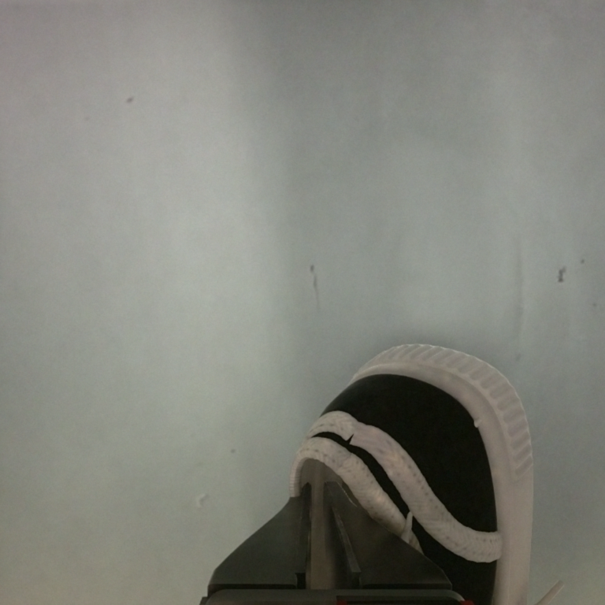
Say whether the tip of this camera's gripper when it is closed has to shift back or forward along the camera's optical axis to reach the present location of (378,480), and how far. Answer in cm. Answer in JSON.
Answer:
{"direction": "back", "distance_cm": 3.5}

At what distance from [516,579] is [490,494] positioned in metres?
0.045

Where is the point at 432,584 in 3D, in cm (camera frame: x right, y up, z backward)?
(3.0, -6.6, -10.7)

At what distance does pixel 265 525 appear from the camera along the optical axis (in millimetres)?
140

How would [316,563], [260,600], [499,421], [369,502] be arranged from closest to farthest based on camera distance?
[260,600]
[369,502]
[499,421]
[316,563]

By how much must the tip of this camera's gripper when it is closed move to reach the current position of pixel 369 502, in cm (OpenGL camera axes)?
(1.4, 2.3, 3.6)

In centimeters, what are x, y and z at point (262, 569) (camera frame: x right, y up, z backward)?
(-1.0, -6.6, -11.4)

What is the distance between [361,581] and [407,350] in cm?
10.3

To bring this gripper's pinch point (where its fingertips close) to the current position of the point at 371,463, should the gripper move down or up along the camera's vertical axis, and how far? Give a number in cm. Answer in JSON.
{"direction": "up", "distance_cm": 3.5}

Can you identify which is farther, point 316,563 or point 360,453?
point 316,563

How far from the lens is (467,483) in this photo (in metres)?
0.154

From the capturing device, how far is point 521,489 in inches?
6.96

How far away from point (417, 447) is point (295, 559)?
54 millimetres

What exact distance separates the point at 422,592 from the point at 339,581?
35mm

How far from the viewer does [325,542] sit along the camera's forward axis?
0.171 meters

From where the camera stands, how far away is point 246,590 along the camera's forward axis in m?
0.105

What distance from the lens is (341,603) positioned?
0.332 ft

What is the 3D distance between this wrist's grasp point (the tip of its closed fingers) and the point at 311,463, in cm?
2.2

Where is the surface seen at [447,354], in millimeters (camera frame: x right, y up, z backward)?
(61, -22, -194)

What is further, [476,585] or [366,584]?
[476,585]

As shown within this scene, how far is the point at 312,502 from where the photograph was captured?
18.7cm

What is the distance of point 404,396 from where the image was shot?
160mm

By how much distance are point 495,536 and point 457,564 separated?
19 millimetres

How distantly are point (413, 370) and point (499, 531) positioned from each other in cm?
6.2

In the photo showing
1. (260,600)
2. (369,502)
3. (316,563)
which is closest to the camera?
(260,600)

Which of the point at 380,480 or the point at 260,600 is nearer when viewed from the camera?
the point at 260,600

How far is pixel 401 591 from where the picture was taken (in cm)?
10.4
